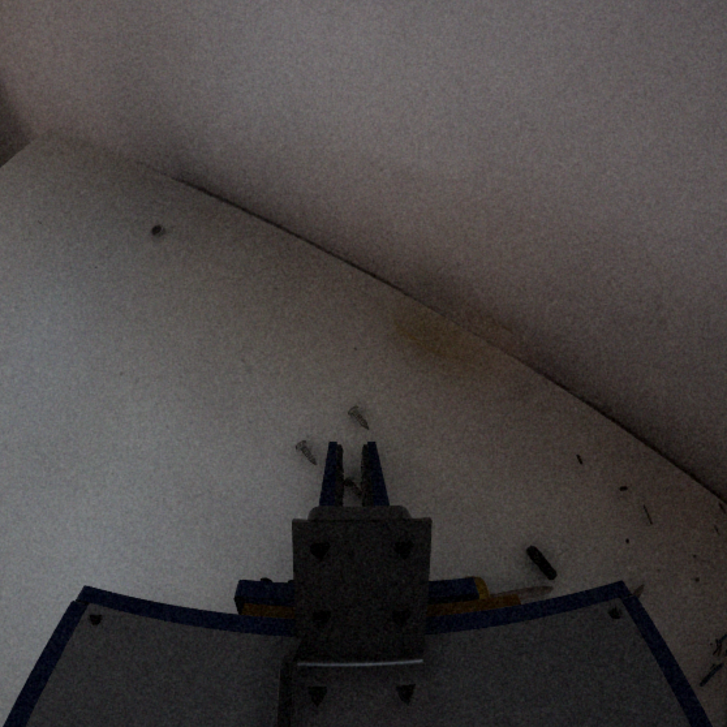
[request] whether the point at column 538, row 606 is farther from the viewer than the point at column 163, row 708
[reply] Yep.
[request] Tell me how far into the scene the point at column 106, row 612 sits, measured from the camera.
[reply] 74 mm.
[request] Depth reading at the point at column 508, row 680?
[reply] 65 mm.
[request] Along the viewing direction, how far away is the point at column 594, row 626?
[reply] 75 mm.
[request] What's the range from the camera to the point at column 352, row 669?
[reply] 68 mm.
